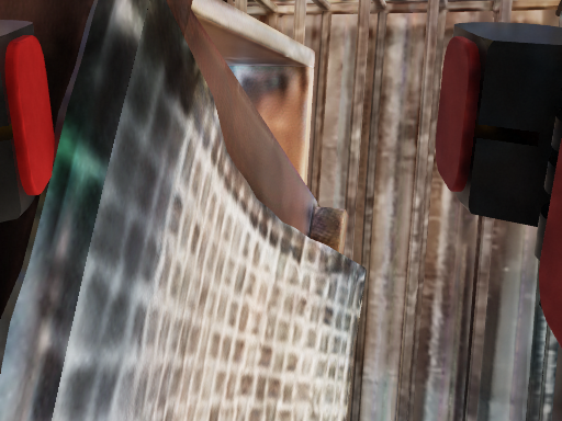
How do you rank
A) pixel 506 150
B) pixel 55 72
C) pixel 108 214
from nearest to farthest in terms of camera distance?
1. pixel 506 150
2. pixel 108 214
3. pixel 55 72

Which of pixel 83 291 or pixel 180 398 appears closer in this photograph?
pixel 83 291

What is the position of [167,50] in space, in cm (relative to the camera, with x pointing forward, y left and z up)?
(21.6, 3.9, 5.5)

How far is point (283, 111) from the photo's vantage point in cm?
61.4

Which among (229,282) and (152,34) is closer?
(152,34)

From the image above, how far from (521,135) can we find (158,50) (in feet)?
0.403

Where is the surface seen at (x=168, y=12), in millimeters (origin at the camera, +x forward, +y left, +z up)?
(212, 38, 67)

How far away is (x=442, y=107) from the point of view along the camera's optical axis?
15.9 centimetres

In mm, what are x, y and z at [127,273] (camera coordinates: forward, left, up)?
(207, 50, -21)

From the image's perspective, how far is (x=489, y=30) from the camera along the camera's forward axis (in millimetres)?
148

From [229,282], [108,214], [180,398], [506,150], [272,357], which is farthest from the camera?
[272,357]

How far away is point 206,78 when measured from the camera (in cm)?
34.5

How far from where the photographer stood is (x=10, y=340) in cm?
14.6

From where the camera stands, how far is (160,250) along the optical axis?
0.240 m

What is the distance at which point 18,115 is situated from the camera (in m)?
0.131

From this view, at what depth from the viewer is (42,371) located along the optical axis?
154 mm

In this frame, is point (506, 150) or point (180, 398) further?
point (180, 398)

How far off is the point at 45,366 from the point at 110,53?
0.277 ft

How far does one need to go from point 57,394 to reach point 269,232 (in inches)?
11.26

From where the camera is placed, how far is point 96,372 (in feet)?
0.621

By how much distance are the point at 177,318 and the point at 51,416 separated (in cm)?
12.9

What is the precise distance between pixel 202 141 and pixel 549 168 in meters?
0.182

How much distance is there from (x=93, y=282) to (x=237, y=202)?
20.1 centimetres
